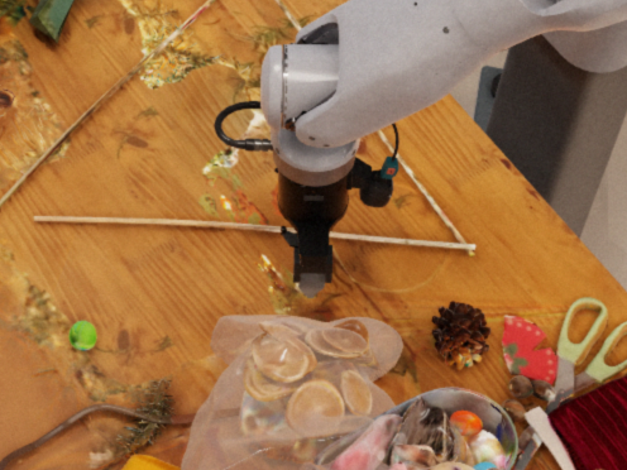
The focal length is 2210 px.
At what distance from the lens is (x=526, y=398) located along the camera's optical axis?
2170 millimetres

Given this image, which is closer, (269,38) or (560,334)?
(560,334)

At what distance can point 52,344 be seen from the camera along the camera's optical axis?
84.56 inches

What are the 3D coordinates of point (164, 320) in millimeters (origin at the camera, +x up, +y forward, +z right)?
(-84, 2176, -146)

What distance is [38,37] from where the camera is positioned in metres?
2.354

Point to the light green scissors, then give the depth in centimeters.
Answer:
(568, 359), 219.0 centimeters

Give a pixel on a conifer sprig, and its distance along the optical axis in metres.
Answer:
(144,433), 2.094 metres

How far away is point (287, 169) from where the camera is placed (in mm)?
2019

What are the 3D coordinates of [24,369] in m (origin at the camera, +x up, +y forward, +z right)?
(-0.130, 2.129, -0.278)

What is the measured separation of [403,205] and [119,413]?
1.257 feet

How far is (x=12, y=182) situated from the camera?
7.373 feet

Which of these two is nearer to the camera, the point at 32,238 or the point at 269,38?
the point at 32,238

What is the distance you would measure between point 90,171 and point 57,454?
0.328 meters

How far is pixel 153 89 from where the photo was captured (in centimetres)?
233.1

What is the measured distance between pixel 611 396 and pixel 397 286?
0.243m

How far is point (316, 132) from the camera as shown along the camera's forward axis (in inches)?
76.07

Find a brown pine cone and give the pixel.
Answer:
(464,341)

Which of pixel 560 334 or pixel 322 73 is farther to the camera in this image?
pixel 560 334

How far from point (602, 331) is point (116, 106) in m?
0.555

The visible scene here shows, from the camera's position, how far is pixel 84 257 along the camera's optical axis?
220.7 centimetres
